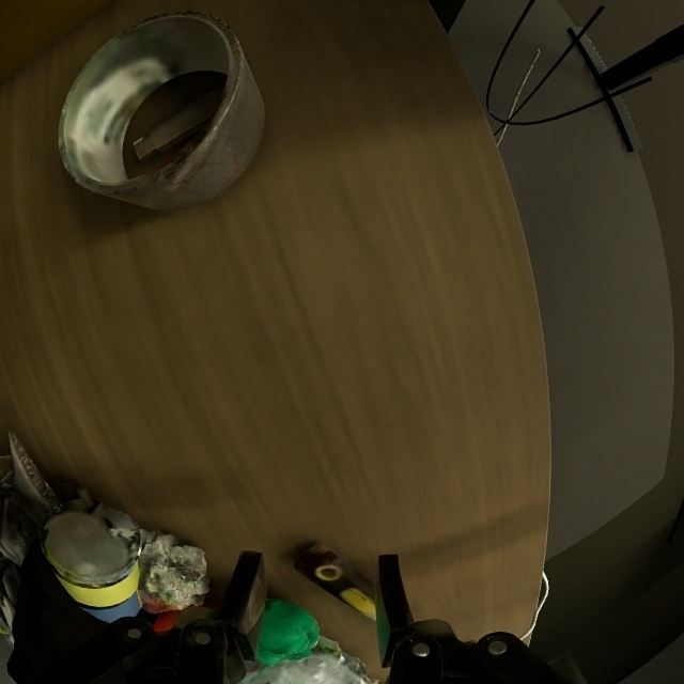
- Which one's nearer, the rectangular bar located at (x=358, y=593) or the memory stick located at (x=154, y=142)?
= memory stick
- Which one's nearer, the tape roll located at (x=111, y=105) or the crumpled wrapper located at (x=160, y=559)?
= tape roll
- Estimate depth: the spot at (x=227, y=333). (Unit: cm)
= 15.9
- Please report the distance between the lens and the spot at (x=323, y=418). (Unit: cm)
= 17.0
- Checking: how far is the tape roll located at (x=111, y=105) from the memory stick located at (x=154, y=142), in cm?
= 3.4
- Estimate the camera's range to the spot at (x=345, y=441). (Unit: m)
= 0.173
